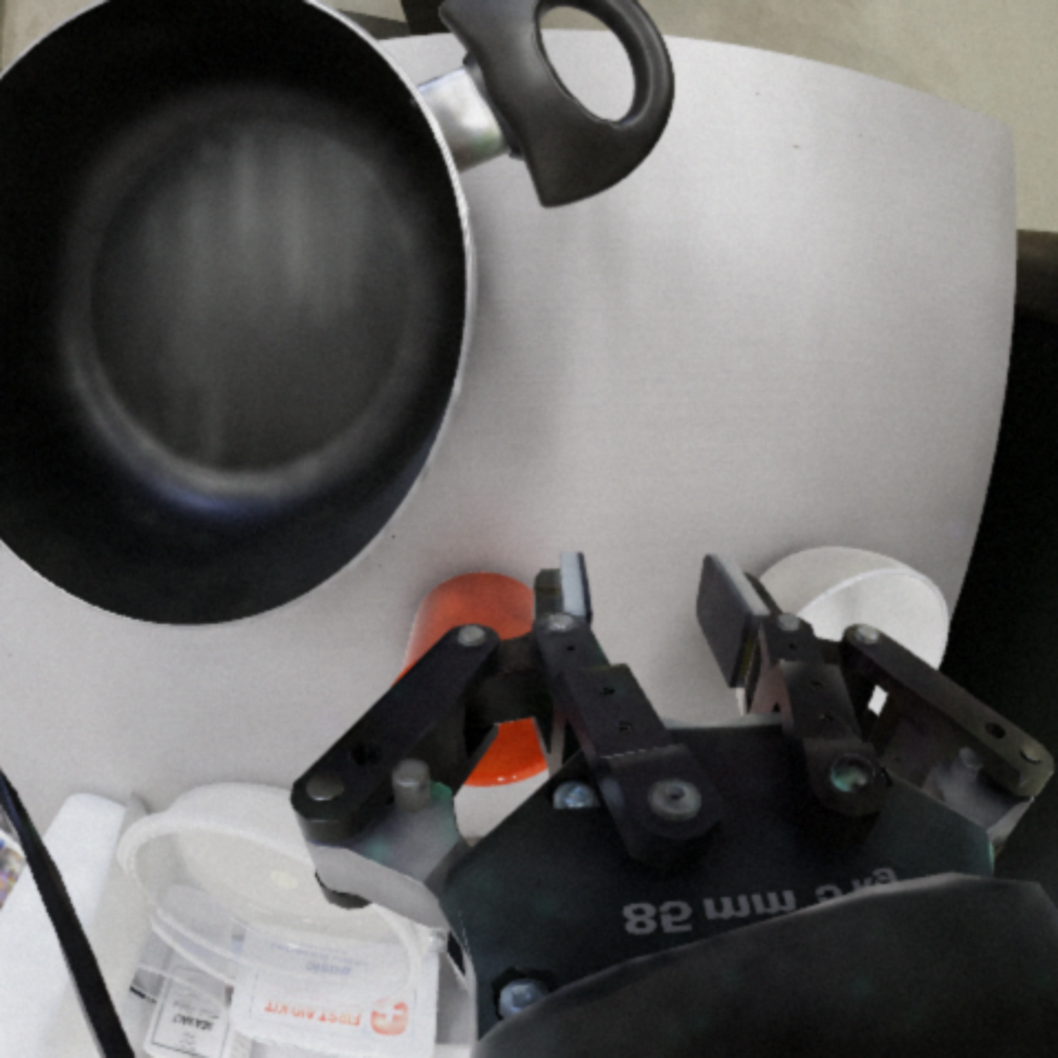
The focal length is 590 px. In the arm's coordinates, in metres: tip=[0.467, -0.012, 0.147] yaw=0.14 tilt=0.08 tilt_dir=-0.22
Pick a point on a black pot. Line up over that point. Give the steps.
Black pot: pixel (177, 366)
Going straight down, the gripper lands at: (576, 445)
Gap right in the image ≈ -0.205 m
Gap up in the image ≈ 0.049 m
Image right, in the arm's axes = (cos(yaw), sin(yaw)) = (cos(0.14), sin(0.14)) = (0.990, 0.140)
Image up, in the arm's axes = (-sin(yaw), cos(yaw)) = (-0.140, 0.990)
Move = gap right × image right + gap up × image up = -0.205 × (0.990, 0.140) + 0.049 × (-0.140, 0.990) = (-0.210, 0.020) m
Goal = tip + move = (0.467, -0.012) + (-0.210, 0.020) = (0.257, 0.008) m
Length of the move = √((-0.210)² + 0.020²) = 0.211 m
Lined up before the move (within 0.02 m)? 0.211 ≥ 0.02, so no
